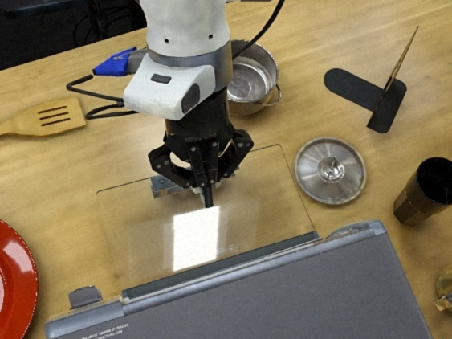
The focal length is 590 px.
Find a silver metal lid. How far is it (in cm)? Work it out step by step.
Position in the image: (345, 176)
Endpoints: (297, 154), (363, 187)
Size in the image = √((363 − 297)² + (187 − 154)²) = 74 px
Actual size ≈ 12.1 cm
Distance from the camera = focal length × actual size / size in the image = 590 × 12.1 / 74 = 96.5 cm
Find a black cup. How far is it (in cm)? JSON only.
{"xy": [437, 183], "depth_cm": 90.0}
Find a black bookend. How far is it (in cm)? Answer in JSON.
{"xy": [360, 92], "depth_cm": 103.5}
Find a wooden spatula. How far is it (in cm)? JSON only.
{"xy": [43, 116], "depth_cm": 93.1}
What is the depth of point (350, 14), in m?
1.104
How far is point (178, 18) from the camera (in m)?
0.555
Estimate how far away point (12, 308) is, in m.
0.804
